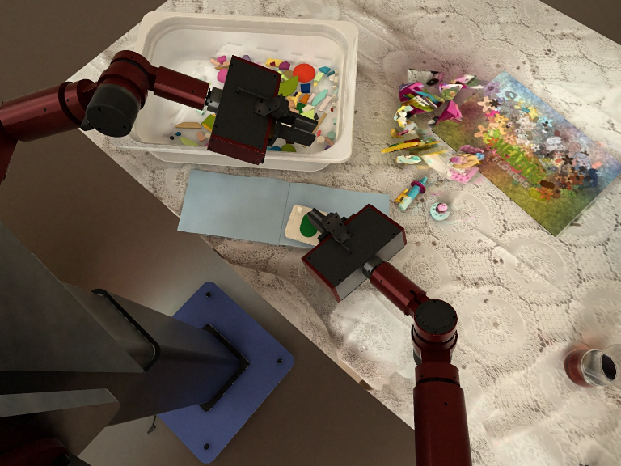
From the lens, the jigsaw puzzle at 568,163 is about 81 cm away.
The range from the camera to the teal brick toy at 416,189 is 78 cm.
Depth-wise, of the magenta toy build at 403,114 and the spot at 232,350, the nearer is the magenta toy build at 403,114.
The distance separating the teal brick toy at 416,189 and the jigsaw puzzle at 568,163 is roughly 31 cm.
distance from the magenta toy build at 403,114 to the spot at 230,223 is roughly 39 cm
Straight-line distance, the spot at 309,110 to the spot at 208,160: 23 cm.
distance from the spot at 310,244 to the spot at 283,156 is roughly 17 cm
